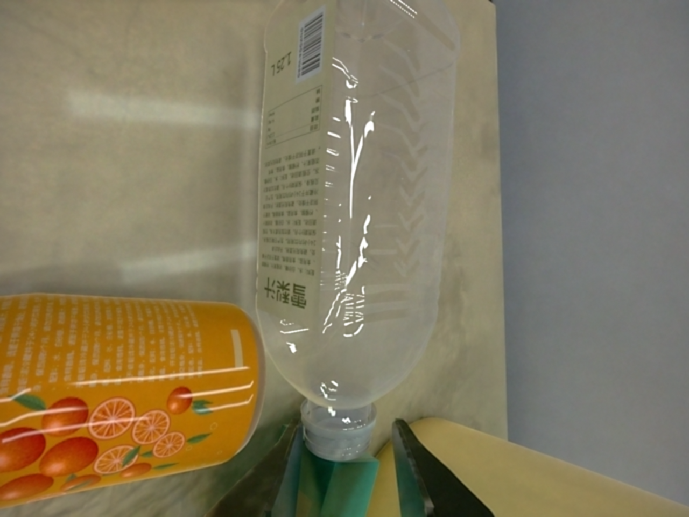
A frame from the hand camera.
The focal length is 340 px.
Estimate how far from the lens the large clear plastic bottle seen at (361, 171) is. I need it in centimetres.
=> 13.1
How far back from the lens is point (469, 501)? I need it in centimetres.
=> 12.5
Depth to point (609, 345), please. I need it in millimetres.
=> 397
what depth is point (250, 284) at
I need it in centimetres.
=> 18.8
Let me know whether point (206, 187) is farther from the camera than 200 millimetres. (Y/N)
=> N
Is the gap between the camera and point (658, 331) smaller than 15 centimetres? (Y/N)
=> N
